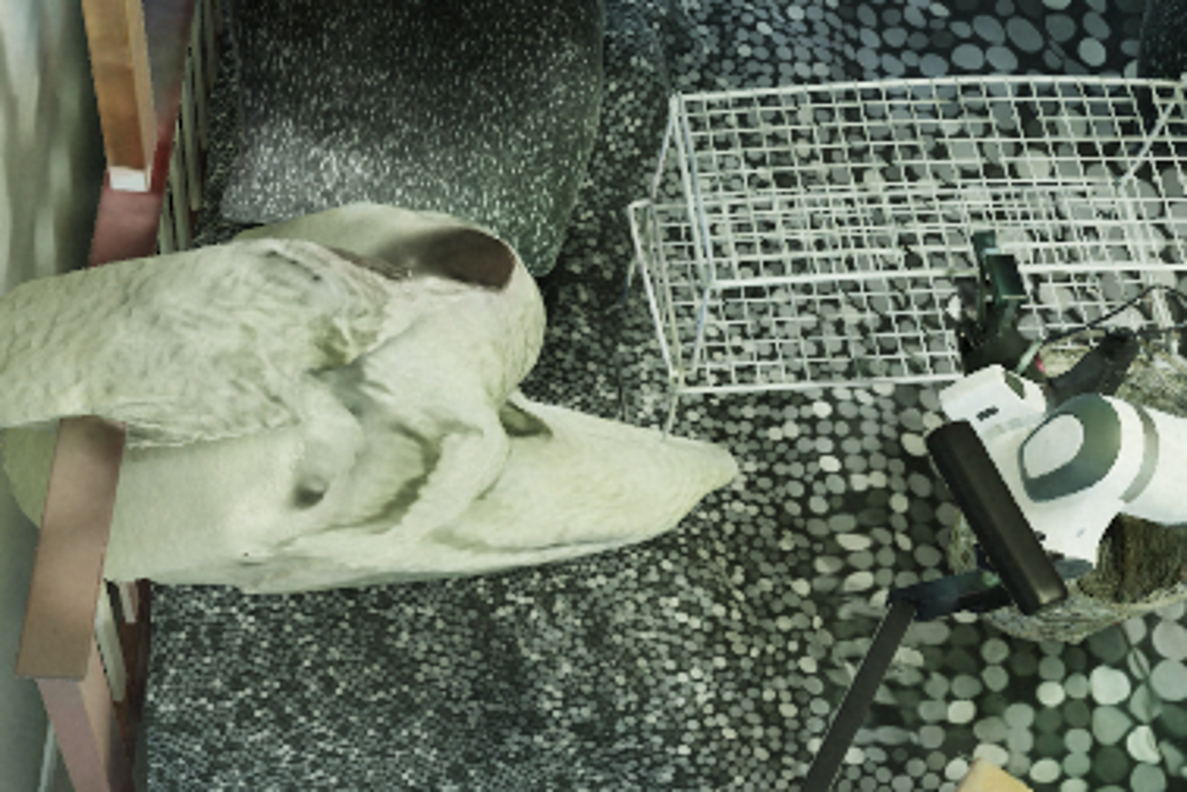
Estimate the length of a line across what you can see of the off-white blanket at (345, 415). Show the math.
True size ≈ 42.4 cm
Edge pixels: (313, 213), (372, 584)
Size in the image = √((372 - 313)² + (584 - 213)²) = 376 px
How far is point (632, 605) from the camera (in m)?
2.157
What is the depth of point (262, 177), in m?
2.257
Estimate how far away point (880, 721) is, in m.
2.172
